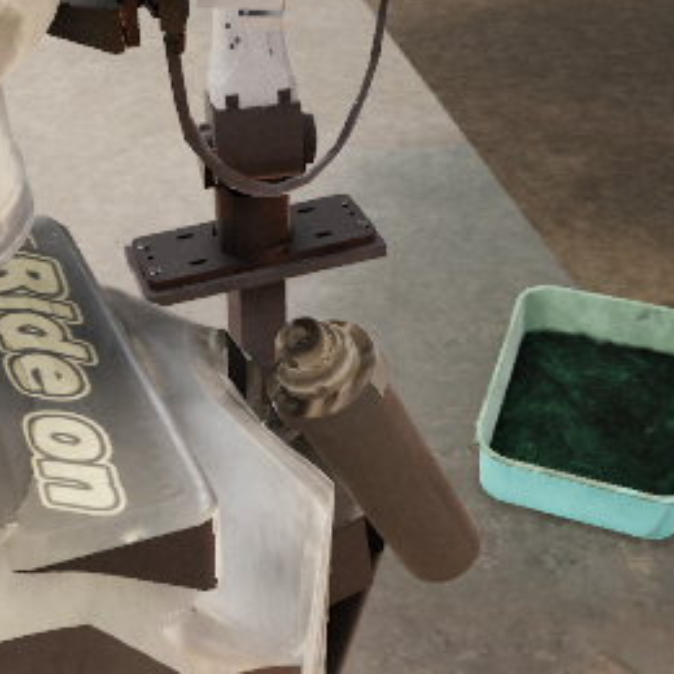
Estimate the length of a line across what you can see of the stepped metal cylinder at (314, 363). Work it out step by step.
Real span ~ 4.1 cm
Endpoints: (282, 388), (349, 338)
Span in the image = sqrt((349 - 282)**2 + (388 - 338)**2) = 84 px
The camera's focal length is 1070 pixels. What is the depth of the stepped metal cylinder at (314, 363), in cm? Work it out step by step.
Depth = focal length * real span / span in the image = 1070 * 4.1 / 84 = 52.2 cm
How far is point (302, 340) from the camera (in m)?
0.521
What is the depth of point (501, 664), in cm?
142.5
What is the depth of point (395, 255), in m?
2.193
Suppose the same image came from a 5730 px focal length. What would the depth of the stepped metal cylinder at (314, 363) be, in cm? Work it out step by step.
Depth = focal length * real span / span in the image = 5730 * 4.1 / 84 = 279.7 cm
